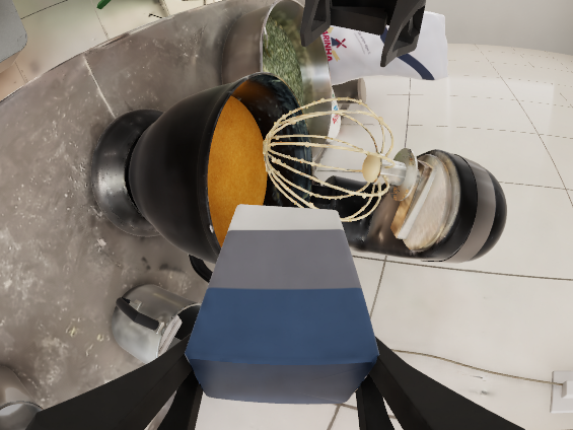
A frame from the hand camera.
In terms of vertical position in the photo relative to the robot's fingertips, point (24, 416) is further down.
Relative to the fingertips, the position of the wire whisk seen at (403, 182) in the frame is higher.
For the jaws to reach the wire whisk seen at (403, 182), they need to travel 12.1 centimetres to the right, 1.5 centimetres up and 19.8 centimetres forward.
